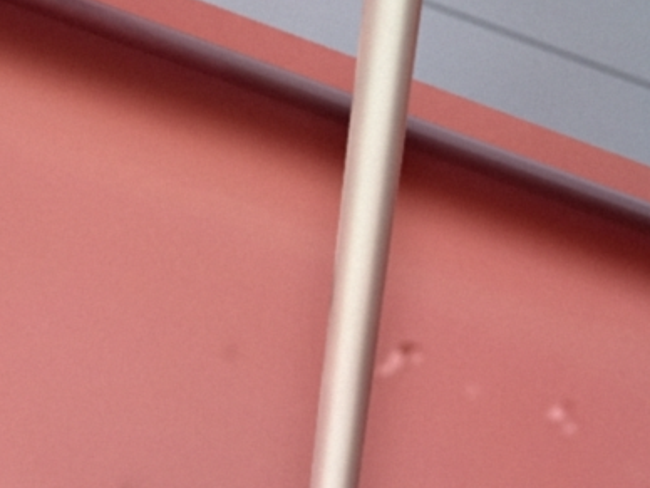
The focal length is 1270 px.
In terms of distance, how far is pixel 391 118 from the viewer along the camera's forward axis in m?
0.128

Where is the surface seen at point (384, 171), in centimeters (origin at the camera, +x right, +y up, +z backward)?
(0.6, 0.7, -13.1)

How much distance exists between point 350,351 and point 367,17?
3.8 centimetres

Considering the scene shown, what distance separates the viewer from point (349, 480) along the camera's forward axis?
5.88 inches

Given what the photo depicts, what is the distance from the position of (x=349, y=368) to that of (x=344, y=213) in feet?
0.060

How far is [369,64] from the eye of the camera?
0.126m

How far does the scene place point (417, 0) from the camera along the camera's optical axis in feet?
0.403

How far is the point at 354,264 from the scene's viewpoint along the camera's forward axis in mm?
136

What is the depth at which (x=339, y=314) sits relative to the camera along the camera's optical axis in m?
0.139

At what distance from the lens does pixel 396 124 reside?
0.129 metres

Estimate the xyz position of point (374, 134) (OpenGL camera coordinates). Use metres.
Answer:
(0.005, 0.011, -0.128)

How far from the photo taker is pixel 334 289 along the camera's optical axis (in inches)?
5.48

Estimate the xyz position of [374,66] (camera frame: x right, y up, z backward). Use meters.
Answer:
(0.005, 0.018, -0.125)

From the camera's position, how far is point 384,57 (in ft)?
0.409
